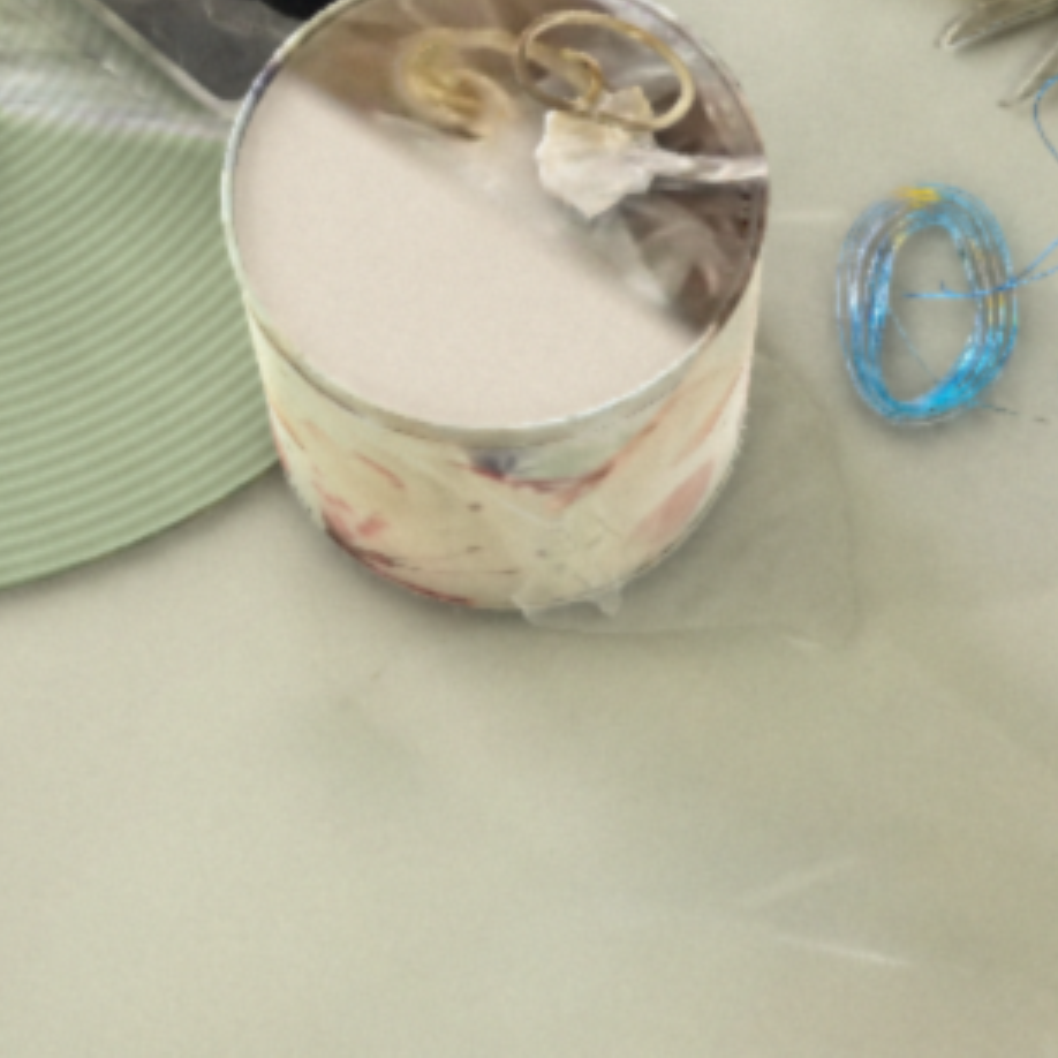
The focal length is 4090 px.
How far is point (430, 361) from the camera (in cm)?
98.4
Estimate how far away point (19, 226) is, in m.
1.121
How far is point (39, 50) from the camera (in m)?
1.146
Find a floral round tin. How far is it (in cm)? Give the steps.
Location: (513, 302)
Edge pixels: (245, 309), (691, 29)
Apparent size = sqrt((691 - 245)^2 + (309 - 29)^2) = 527 px
True size ≈ 13.5 cm
Distance from the camera = focal length * true size / apparent size = 4090 * 13.5 / 527 = 104.8 cm
